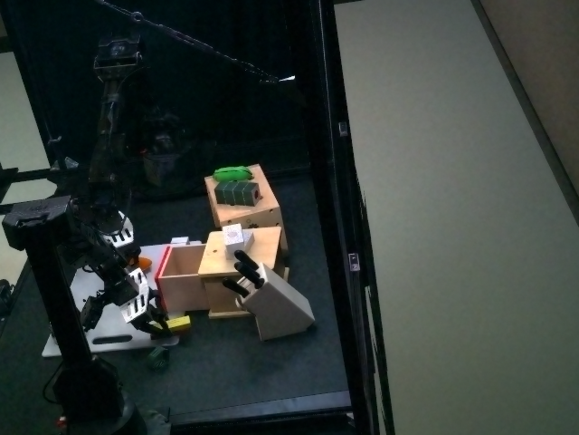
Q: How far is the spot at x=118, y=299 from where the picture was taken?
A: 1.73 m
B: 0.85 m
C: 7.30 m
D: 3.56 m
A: A
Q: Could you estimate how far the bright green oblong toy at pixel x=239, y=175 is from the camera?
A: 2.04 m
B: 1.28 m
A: A
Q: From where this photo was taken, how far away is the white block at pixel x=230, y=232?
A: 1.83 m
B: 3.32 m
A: A
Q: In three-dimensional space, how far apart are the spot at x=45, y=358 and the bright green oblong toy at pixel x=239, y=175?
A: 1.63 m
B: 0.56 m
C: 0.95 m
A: B
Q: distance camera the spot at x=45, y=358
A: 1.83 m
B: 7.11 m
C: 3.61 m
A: A
